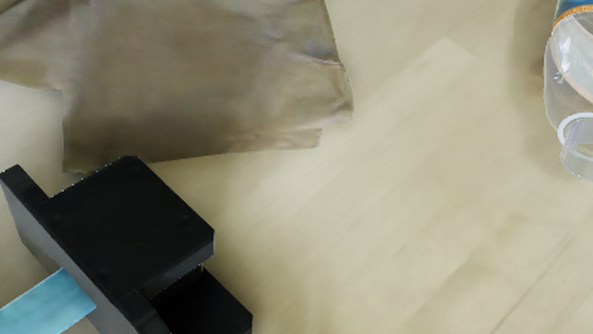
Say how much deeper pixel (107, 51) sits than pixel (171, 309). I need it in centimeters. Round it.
About 9 centimetres.
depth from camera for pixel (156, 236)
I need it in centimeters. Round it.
Its depth is about 26 centimetres.
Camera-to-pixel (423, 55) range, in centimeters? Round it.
37 centimetres or so.
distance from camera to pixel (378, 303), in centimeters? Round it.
Maybe 29 centimetres.
